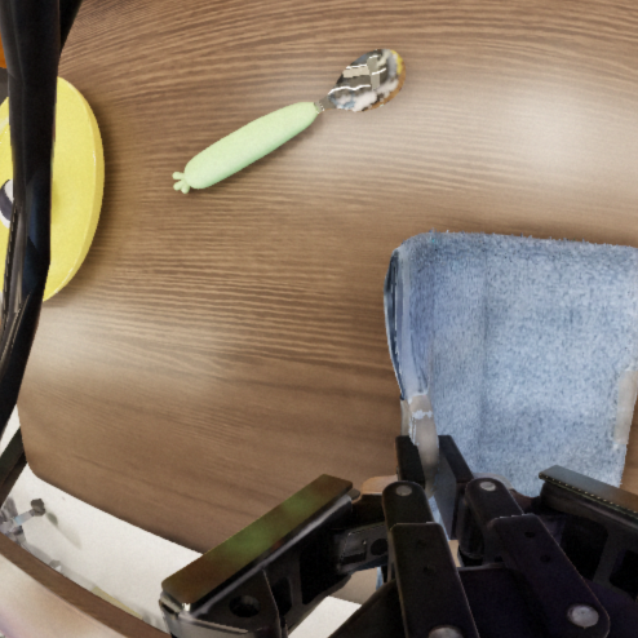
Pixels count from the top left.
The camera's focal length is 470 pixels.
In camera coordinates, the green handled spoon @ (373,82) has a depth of 22.3 cm.
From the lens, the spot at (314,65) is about 23.6 cm away.
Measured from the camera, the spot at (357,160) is 23.7 cm away.
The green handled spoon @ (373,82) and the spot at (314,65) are 3.9 cm apart.
